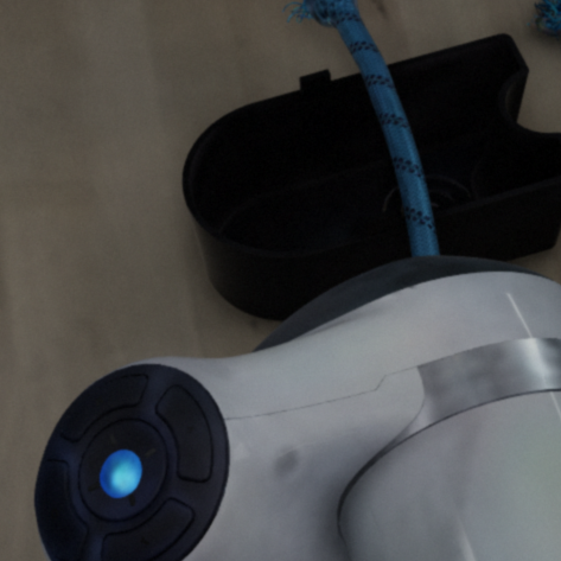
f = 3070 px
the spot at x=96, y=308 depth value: 1435 millimeters.
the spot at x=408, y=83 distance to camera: 1449 millimeters.
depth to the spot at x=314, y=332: 944 millimeters.
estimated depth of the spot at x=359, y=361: 926 millimeters.
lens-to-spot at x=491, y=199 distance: 1387 millimeters.
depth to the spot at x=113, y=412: 922 millimeters.
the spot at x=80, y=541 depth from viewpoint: 914 millimeters.
